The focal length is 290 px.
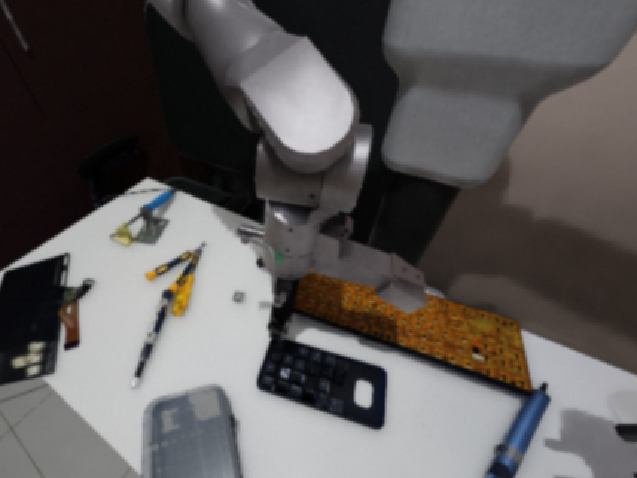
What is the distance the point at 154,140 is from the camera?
128.0 cm

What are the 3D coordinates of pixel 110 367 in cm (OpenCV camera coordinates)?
(-31.0, 19.2, 35.8)

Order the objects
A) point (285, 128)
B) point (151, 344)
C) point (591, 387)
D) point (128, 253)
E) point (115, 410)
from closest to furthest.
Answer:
point (285, 128), point (115, 410), point (151, 344), point (591, 387), point (128, 253)

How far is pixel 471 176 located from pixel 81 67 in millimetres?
1267

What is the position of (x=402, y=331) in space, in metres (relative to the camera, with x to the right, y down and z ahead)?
(0.116, 0.142, 0.459)

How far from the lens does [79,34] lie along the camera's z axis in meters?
0.896

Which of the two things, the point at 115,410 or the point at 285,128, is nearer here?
the point at 285,128

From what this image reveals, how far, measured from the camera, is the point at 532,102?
455 mm

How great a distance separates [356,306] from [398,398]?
14.0 centimetres

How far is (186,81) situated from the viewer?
3.195 ft

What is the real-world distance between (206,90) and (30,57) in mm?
563

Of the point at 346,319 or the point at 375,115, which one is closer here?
the point at 346,319

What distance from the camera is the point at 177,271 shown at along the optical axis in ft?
1.647

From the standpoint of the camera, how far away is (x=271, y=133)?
0.616 feet

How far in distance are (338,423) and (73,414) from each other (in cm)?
112.0

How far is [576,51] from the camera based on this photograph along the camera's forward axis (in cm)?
39.4

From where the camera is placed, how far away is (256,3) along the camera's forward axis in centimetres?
101.8
